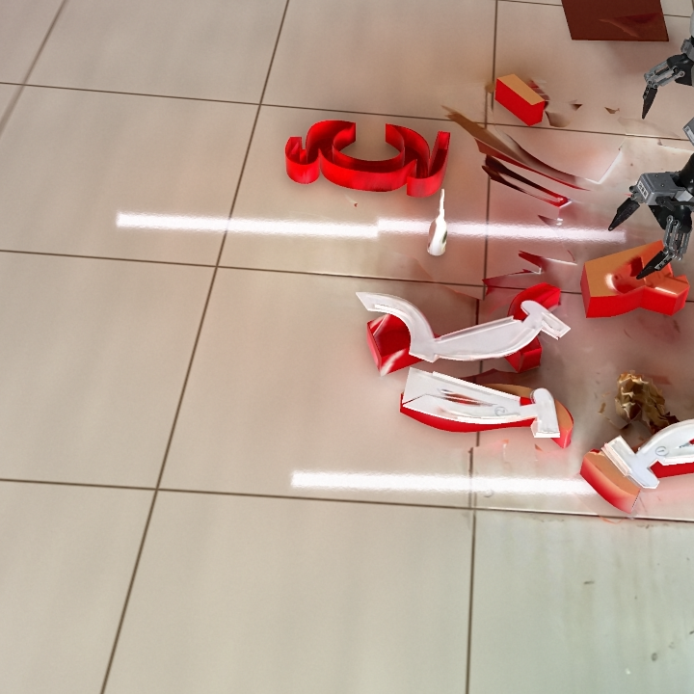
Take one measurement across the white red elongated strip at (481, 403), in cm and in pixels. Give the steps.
Real span ≈ 21.0 cm
Endpoints: (404, 391), (555, 415)
Span in pixels = √((555 − 404)² + (415 − 391)²) = 153 px
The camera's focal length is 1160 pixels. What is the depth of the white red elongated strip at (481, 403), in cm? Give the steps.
Depth = focal length × real span ÷ span in pixels = 1160 × 21.0 ÷ 153 = 159.2 cm
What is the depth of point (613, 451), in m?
1.539
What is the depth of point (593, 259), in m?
1.796
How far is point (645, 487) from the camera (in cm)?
151.7
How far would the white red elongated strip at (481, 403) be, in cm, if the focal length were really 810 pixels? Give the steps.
Depth = focal length × real span ÷ span in pixels = 810 × 21.0 ÷ 153 = 111.2 cm
